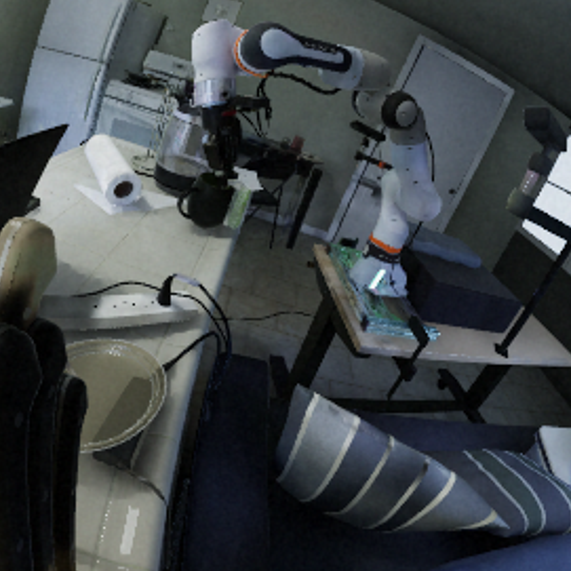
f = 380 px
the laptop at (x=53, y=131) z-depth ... 43.7 centimetres
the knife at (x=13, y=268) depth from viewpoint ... 9.4 centimetres
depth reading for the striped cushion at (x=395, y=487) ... 60.6 centimetres
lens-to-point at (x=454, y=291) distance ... 119.1 centimetres
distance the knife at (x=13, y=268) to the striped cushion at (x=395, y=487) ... 68.6 centimetres
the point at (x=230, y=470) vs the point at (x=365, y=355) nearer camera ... the point at (x=230, y=470)
